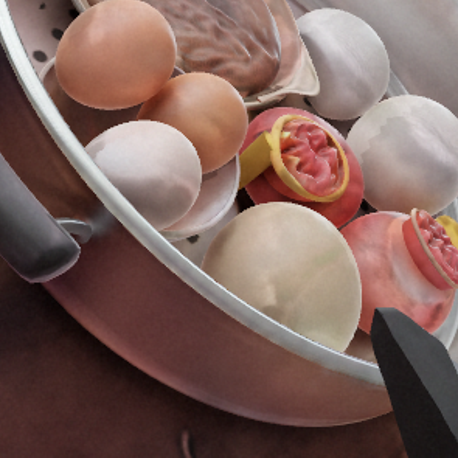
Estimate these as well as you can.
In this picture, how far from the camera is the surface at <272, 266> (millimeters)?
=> ~293 mm
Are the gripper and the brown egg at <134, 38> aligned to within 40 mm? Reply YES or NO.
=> YES
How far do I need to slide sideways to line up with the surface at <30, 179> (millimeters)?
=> left by 54 mm
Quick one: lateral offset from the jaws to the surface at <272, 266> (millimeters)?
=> right by 39 mm
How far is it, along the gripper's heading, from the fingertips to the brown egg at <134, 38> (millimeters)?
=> ~176 mm
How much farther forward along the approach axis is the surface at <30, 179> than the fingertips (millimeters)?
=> ~118 mm
